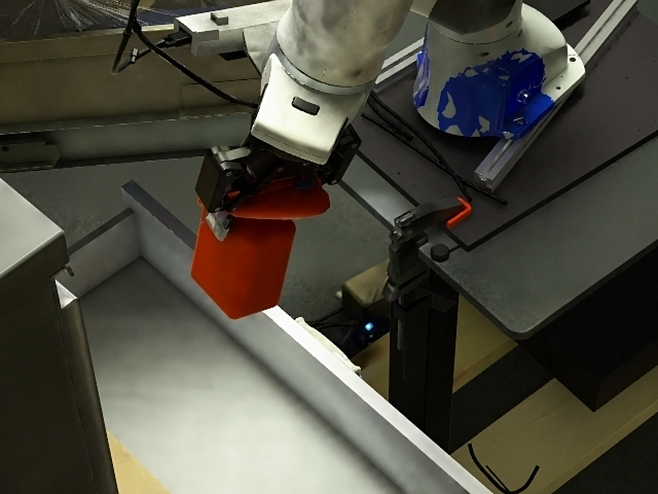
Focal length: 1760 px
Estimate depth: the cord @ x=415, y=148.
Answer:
2.17 m
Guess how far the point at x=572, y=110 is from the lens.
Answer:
2.22 m
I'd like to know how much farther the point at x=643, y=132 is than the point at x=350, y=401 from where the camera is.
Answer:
0.31 m
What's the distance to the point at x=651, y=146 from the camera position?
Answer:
2.20 m
